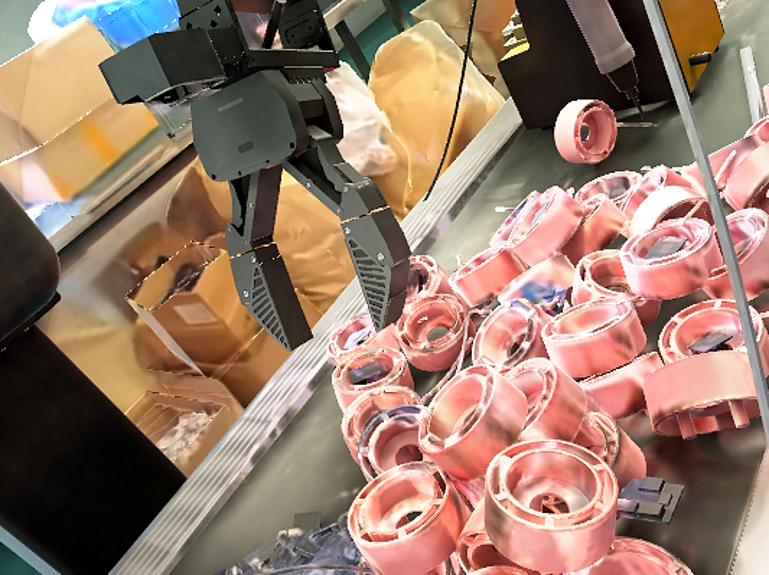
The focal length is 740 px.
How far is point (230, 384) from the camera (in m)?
1.82
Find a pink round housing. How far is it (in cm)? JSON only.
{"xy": [566, 467], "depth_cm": 32.8}
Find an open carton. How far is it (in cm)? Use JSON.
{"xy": [217, 324], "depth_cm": 182.6}
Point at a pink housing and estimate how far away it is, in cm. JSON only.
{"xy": [370, 525], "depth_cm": 36.7}
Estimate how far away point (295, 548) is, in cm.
44.4
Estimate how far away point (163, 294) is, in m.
2.00
